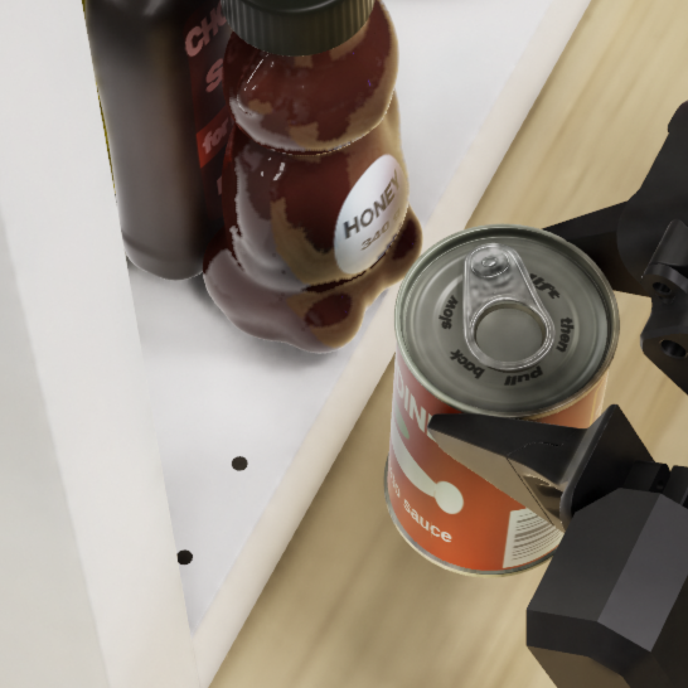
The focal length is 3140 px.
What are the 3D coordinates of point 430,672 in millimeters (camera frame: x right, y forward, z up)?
(24, 866, -90)

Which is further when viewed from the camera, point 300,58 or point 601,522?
point 300,58

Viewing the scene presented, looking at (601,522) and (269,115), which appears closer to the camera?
(601,522)

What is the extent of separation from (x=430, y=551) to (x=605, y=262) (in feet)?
0.321

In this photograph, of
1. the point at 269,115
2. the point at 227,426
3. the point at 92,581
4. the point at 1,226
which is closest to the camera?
the point at 1,226

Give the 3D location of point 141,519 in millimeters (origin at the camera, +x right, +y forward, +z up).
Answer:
(-48, 750, -42)

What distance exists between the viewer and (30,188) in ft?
1.988

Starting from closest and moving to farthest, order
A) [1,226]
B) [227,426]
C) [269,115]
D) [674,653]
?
[1,226] → [674,653] → [269,115] → [227,426]

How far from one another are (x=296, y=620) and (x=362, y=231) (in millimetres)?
116

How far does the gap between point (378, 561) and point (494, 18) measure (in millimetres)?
170

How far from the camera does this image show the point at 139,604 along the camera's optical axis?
77.4 centimetres

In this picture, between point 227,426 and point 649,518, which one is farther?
point 227,426

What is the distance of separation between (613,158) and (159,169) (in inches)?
6.86

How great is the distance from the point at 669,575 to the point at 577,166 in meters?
0.308

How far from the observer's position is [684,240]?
0.642m

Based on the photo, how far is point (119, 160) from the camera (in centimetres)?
84.6

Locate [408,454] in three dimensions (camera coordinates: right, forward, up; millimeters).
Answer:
(16, 788, -28)

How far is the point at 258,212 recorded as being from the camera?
32.24 inches

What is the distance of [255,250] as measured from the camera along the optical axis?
32.80 inches

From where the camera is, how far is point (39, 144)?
1.974 ft

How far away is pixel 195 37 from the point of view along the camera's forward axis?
0.800 m

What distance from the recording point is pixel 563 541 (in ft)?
2.208

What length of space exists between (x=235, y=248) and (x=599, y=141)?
0.158 m
